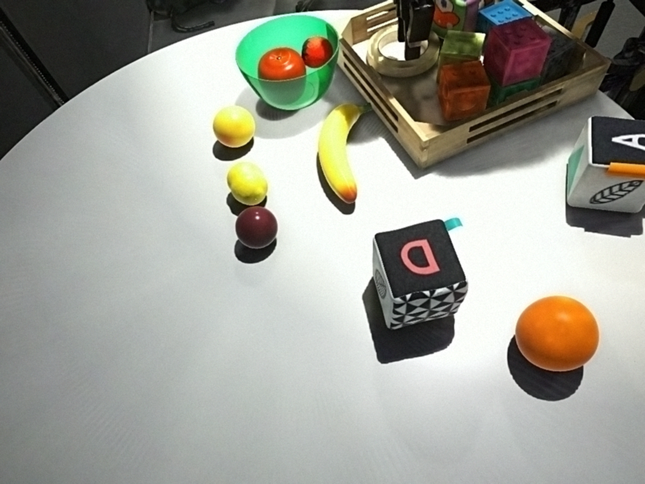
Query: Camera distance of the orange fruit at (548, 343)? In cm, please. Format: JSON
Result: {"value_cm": 38.6}
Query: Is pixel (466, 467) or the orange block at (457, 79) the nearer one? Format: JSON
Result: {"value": "pixel (466, 467)"}
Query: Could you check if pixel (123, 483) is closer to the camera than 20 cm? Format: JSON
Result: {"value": false}
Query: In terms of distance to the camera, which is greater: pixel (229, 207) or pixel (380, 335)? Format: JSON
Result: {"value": "pixel (229, 207)"}
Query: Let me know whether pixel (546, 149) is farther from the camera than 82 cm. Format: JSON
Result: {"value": false}
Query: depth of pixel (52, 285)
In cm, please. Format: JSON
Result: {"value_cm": 55.6}
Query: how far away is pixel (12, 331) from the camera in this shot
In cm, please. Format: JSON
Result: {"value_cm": 52.8}
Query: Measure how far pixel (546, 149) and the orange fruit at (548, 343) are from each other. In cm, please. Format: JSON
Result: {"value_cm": 29.9}
